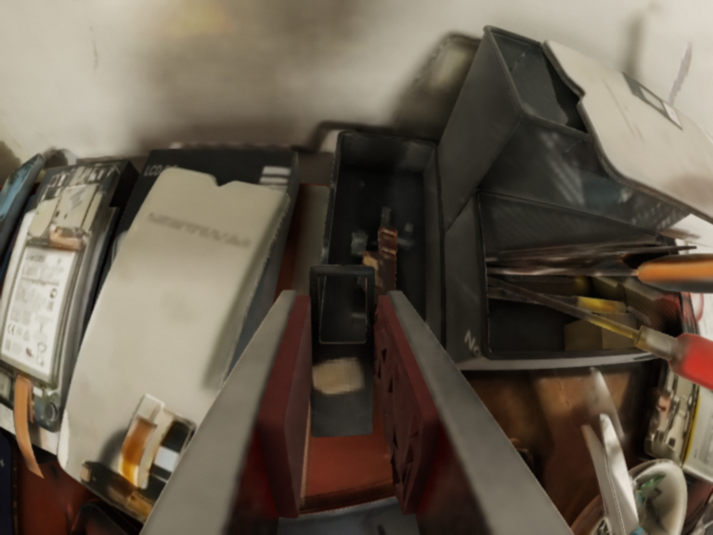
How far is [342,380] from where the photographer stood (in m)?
0.076

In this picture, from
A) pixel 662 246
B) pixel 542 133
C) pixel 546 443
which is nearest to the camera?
pixel 542 133

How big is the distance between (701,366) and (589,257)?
0.087m

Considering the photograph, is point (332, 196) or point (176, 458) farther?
point (332, 196)

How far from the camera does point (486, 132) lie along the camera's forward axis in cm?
9.3

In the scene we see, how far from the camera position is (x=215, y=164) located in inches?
5.64

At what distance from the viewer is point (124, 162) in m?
0.151

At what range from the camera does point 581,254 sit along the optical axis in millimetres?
123

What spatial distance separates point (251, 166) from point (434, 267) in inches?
3.84

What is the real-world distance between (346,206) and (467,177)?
2.80 inches

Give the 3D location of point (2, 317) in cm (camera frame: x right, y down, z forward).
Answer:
(-21.2, 3.0, 10.8)

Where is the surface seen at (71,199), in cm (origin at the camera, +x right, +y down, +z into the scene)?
(-15.9, -3.8, 12.9)

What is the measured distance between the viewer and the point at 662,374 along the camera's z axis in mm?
131

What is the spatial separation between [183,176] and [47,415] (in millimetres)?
136

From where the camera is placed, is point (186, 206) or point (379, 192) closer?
point (186, 206)

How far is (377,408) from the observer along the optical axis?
0.134 meters

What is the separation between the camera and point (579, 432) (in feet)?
0.434
